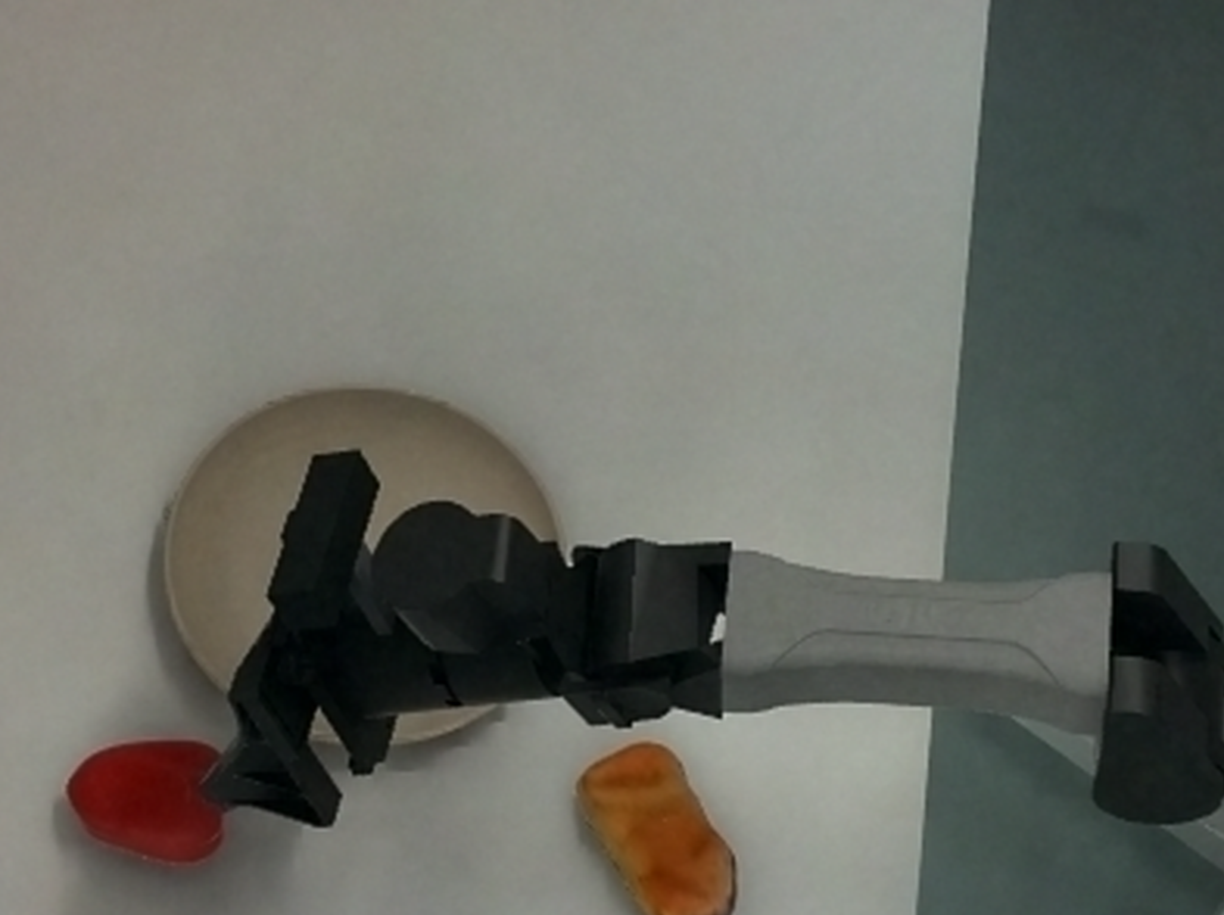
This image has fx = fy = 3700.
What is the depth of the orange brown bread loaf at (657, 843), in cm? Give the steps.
True size ≈ 5.6 cm
Edges: (616, 868), (706, 816)
Apparent size = √((706 - 616)² + (868 - 816)²) = 104 px
Distance from the camera = focal length · true size / apparent size = 3700 · 5.6 / 104 = 199.2 cm
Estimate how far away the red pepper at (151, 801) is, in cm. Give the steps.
True size ≈ 6.2 cm
Edges: (151, 740), (151, 858)
Apparent size = 858 - 740 = 118 px
Distance from the camera = focal length · true size / apparent size = 3700 · 6.2 / 118 = 194.4 cm
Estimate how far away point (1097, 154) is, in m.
3.258
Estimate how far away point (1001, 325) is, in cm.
317.0
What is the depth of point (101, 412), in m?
2.077
